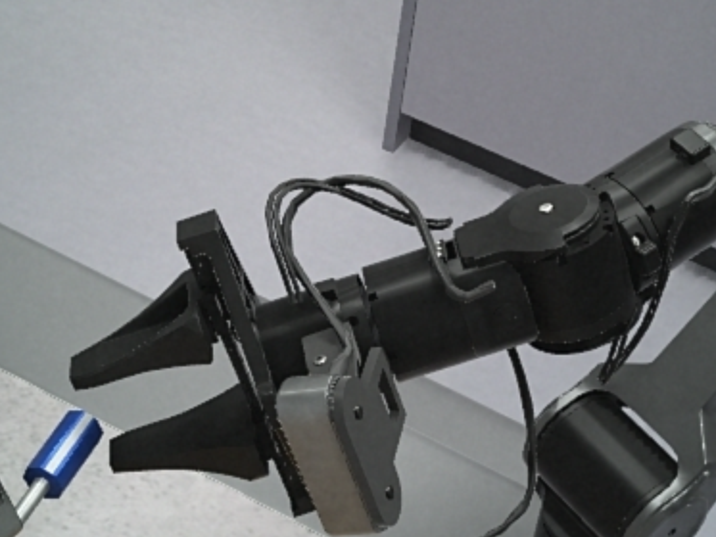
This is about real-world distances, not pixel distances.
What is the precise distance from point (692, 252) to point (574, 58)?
151.0 cm

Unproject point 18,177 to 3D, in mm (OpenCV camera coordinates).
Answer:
(-455, -122, 2480)

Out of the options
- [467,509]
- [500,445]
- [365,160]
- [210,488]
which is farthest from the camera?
[365,160]

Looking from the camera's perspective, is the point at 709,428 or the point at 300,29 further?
the point at 300,29

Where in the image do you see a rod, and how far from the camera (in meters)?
(50, 472), 0.852 meters

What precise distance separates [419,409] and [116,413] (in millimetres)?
586

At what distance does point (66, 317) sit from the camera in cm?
127.4

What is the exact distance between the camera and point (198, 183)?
2.509m

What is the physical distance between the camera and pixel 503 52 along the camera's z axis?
2397 mm

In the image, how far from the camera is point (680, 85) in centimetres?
228.6

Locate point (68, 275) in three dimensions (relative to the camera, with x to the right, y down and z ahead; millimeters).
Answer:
(-204, 5, 1305)

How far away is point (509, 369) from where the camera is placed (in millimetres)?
2307

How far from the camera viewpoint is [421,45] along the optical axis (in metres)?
2.460

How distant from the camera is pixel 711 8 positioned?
7.224 ft

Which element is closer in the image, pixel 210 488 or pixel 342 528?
pixel 342 528

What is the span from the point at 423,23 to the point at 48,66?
57.8 centimetres

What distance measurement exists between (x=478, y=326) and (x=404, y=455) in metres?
0.388

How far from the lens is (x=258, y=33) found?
109.29 inches
